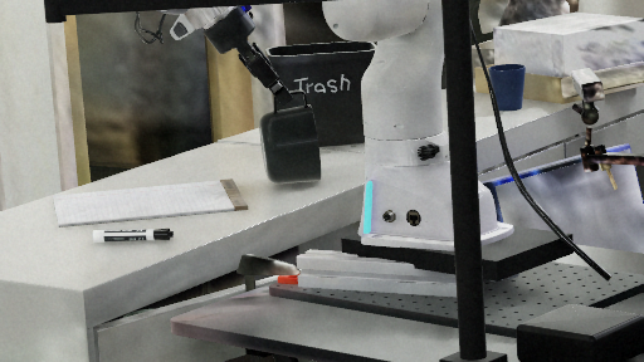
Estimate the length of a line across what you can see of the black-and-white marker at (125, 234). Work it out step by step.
True size ≈ 9.4 cm
Edges: (92, 236), (153, 234)
Size in pixels = √((153 − 92)² + (236 − 234)²) = 61 px
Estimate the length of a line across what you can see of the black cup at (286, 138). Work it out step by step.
True size ≈ 9.3 cm
Edges: (260, 142), (316, 134)
Size in pixels = √((316 − 260)² + (142 − 134)²) = 57 px
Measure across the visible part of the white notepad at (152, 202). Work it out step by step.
True size ≈ 29.8 cm
Edges: (55, 211), (241, 194)
Size in pixels = √((241 − 55)² + (211 − 194)²) = 187 px
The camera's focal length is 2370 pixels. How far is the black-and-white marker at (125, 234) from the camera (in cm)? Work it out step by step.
Distance from the camera = focal length × true size ÷ size in pixels = 2370 × 9.4 ÷ 61 = 365.2 cm
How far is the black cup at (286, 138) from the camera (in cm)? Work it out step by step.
Distance from the camera = focal length × true size ÷ size in pixels = 2370 × 9.3 ÷ 57 = 386.7 cm
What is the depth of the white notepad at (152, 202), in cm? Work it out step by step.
Distance from the camera = focal length × true size ÷ size in pixels = 2370 × 29.8 ÷ 187 = 377.7 cm
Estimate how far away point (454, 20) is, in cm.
279.0
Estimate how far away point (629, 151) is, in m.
4.32
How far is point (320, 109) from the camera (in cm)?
413.8
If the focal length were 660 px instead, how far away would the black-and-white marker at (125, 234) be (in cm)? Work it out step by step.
Distance from the camera = focal length × true size ÷ size in pixels = 660 × 9.4 ÷ 61 = 101.7 cm
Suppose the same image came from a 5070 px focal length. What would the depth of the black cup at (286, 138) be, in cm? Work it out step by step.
Distance from the camera = focal length × true size ÷ size in pixels = 5070 × 9.3 ÷ 57 = 827.2 cm
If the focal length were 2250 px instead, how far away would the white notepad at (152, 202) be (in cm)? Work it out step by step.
Distance from the camera = focal length × true size ÷ size in pixels = 2250 × 29.8 ÷ 187 = 358.6 cm
